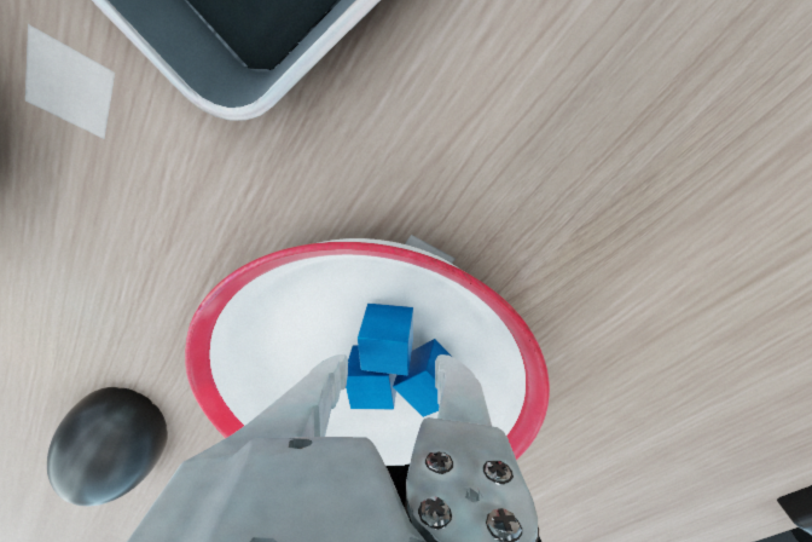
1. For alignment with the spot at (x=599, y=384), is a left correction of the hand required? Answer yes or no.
no
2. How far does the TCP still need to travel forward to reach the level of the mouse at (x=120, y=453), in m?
Something like 0.048 m.
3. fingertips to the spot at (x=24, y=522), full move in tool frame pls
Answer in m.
It's 0.325 m to the left, 0.236 m down and 0.145 m forward in the gripper's frame.
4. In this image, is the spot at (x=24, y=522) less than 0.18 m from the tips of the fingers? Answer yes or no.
no
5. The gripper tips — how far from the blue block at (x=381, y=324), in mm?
About 15 mm.
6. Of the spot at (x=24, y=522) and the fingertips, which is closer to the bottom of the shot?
The spot at (x=24, y=522) is closer to the bottom edge than the fingertips.
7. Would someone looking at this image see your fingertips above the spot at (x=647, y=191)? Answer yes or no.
No.
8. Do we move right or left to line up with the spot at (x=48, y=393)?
Left for the spot at (x=48, y=393).
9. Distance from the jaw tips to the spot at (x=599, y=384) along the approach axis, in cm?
Estimated 2.9 cm.
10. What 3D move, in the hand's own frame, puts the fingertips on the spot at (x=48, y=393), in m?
The hand-frame displacement from the fingertips to the spot at (x=48, y=393) is 0.211 m to the left, 0.063 m down and 0.075 m forward.
